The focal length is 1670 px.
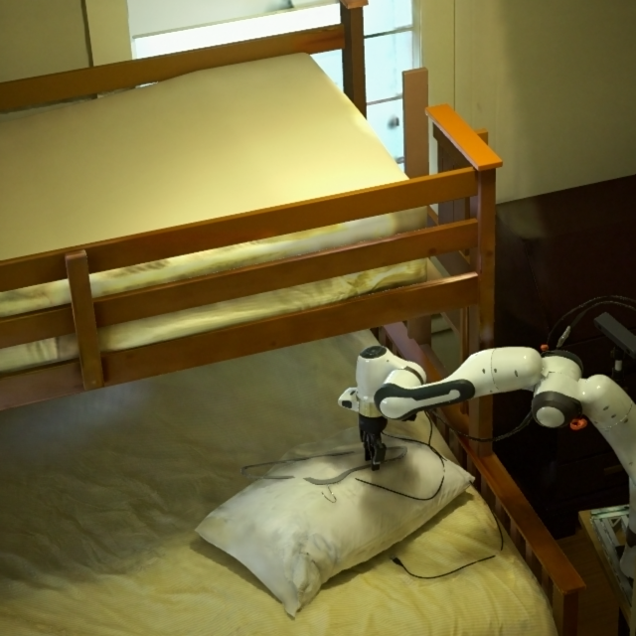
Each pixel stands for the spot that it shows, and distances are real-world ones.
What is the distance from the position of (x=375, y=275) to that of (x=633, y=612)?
62.69 inches

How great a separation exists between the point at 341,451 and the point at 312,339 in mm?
436

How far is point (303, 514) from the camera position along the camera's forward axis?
4.30m

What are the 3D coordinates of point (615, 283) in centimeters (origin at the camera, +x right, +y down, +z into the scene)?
(94.4, -10.9, 531.2)

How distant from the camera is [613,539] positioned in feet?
14.73

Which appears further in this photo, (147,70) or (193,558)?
(147,70)

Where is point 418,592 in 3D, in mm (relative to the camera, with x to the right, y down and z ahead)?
(258, 703, 4282)

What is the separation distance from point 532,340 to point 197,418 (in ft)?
3.75

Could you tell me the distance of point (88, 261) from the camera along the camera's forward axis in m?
3.90

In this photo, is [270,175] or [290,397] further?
[290,397]

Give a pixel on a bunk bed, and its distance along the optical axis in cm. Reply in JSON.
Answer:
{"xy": [459, 234], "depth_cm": 419.5}

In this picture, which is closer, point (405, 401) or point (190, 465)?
point (405, 401)

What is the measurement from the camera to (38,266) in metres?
3.86

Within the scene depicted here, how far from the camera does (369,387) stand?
426.1 centimetres

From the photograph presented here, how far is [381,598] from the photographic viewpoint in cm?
426.6

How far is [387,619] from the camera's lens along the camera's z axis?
419.8 cm

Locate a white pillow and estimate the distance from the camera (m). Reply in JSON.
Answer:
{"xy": [264, 531], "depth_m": 4.301}

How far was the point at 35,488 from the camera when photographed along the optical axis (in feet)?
15.65

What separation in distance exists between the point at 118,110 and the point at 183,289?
2.893 feet
